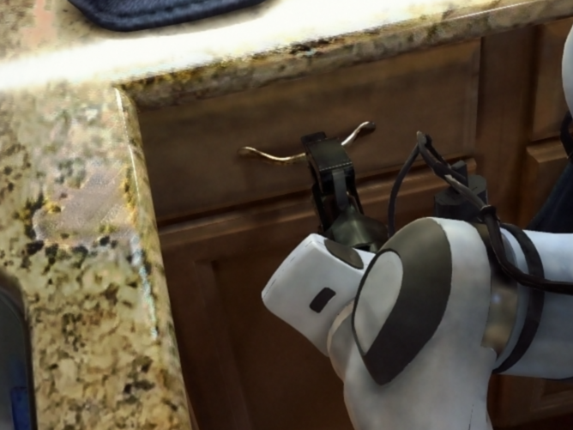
<question>Compute the depth of pixel (354, 269) in camera coordinates. Give it in inches.</question>
<answer>It's 32 inches away.</answer>
<question>Looking at this photo, what's the depth of pixel (524, 123)? Give it in inches.</question>
<answer>About 44 inches from the camera.</answer>
<question>need distance pixel (47, 133) to pixel (337, 110)
Give it in inches.</question>
<answer>Approximately 10 inches.</answer>
